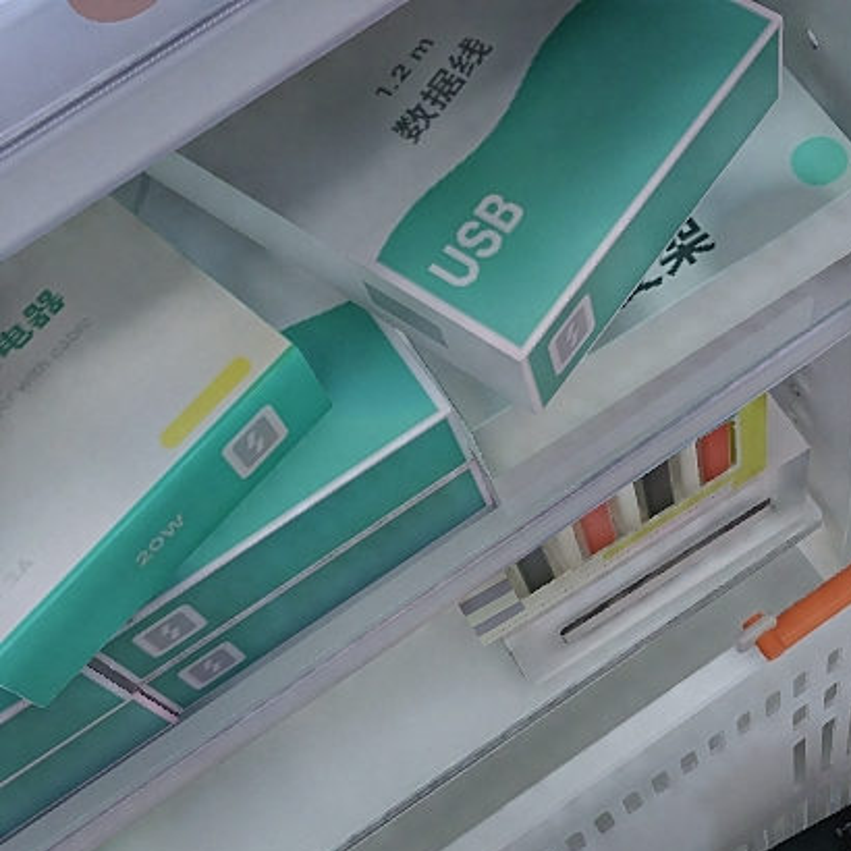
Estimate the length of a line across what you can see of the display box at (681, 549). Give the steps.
Real size ~ 14.2 cm
Opposite edges: (531, 687), (802, 439)
Size in the image = sqrt((802 - 531)**2 + (687 - 439)**2) = 367 px
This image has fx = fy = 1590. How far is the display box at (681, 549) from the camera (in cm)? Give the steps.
Depth = focal length * real size / size in the image = 1590 * 14.2 / 367 = 61.5 cm
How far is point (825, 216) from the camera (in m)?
0.373
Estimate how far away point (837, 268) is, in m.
0.406
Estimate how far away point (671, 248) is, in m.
0.371
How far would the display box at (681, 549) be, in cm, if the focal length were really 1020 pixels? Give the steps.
Depth = focal length * real size / size in the image = 1020 * 14.2 / 367 = 39.5 cm
